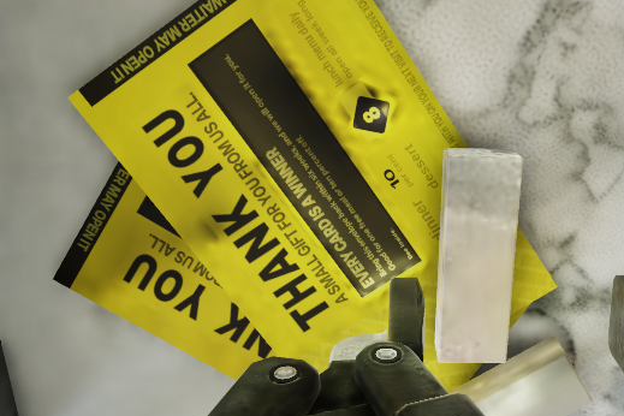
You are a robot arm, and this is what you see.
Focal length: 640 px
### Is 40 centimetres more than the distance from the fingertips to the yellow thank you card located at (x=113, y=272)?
Yes

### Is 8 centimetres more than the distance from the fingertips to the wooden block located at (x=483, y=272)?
Yes

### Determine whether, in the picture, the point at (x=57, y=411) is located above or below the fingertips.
Below

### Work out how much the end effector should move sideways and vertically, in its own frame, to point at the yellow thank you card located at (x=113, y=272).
Left by 13.4 centimetres and down by 1.8 centimetres

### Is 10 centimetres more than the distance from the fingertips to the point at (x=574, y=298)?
Yes

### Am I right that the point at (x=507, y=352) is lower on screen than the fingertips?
Yes

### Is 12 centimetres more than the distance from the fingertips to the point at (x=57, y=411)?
No

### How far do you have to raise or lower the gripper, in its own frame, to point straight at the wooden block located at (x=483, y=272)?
Down by 1.1 centimetres

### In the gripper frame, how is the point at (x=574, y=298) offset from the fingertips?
Right by 3.8 centimetres, down by 3.0 centimetres and forward by 6.9 centimetres

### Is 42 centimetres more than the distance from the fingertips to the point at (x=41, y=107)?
Yes

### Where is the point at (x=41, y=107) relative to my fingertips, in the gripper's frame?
Left by 15.2 centimetres, up by 4.3 centimetres and forward by 6.4 centimetres

